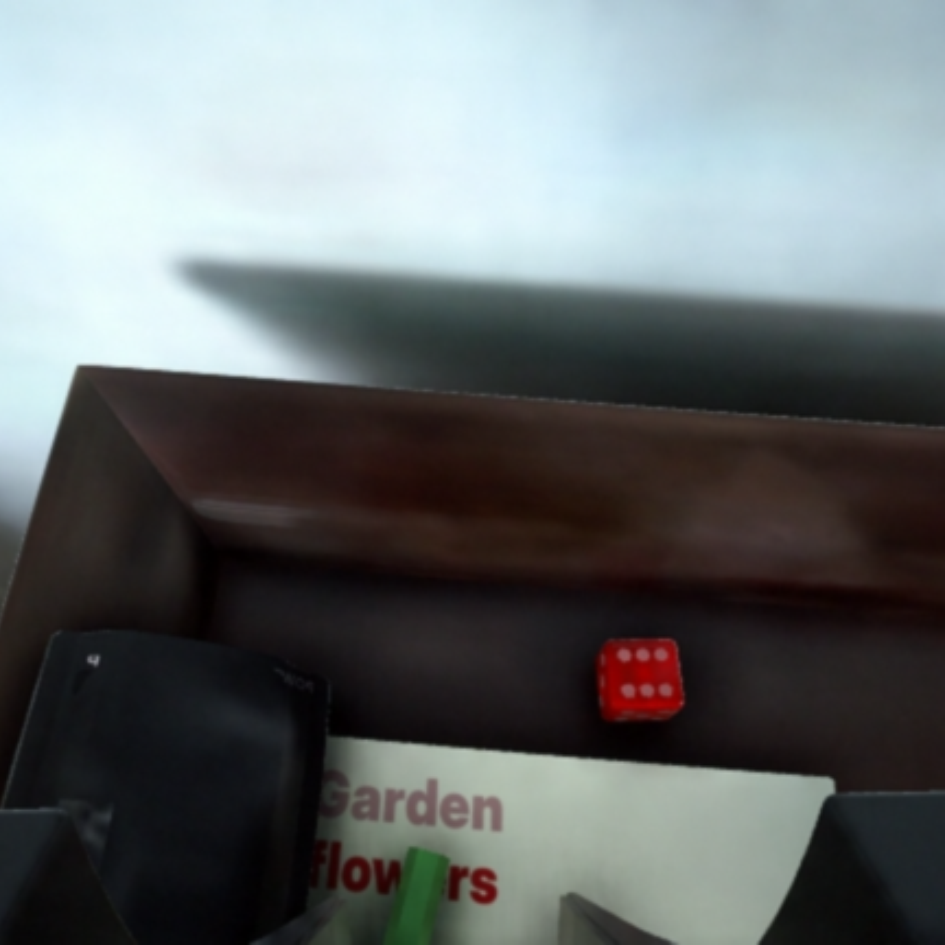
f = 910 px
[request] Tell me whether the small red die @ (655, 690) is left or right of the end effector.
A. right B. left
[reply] A
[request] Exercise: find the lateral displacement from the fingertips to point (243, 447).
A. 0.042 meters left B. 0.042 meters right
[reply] A
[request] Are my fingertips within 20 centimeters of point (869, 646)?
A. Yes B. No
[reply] A
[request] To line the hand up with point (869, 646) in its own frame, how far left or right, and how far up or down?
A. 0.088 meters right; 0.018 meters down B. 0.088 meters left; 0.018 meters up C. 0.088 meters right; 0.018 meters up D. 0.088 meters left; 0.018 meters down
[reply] C
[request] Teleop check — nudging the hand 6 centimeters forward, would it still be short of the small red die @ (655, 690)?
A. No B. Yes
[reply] A
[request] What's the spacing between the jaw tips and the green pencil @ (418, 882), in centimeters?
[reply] 1.0 centimeters
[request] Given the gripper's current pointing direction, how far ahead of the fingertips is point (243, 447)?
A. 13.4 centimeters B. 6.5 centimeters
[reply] B
